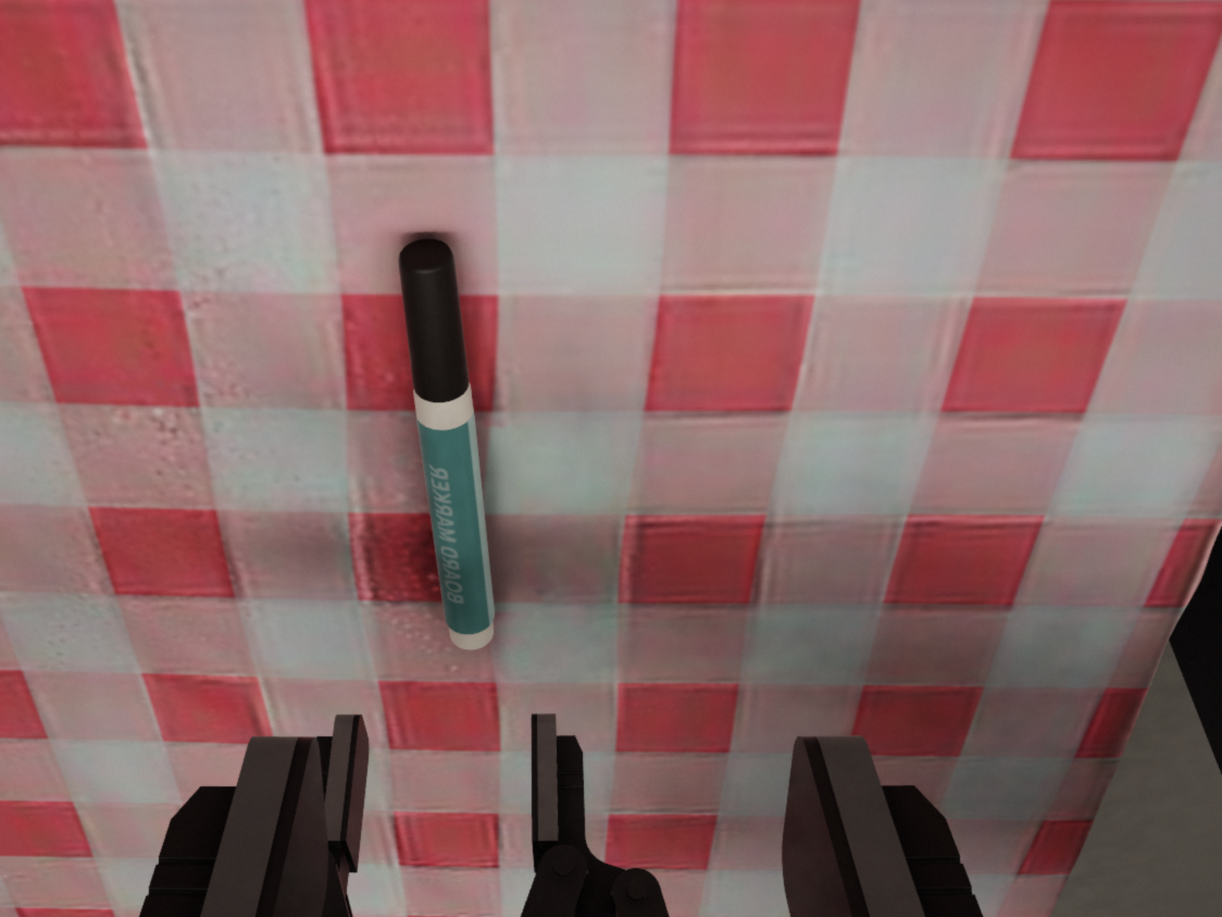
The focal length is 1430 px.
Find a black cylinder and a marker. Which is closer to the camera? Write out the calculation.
Black cylinder: pixel (429, 259), depth ≈ 34.9 cm
Marker: pixel (453, 441), depth ≈ 38.6 cm
Compare the depths: 34.9 < 38.6
Answer: black cylinder
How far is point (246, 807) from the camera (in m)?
0.142
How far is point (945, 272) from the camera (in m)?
0.362
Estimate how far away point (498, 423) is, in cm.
40.1
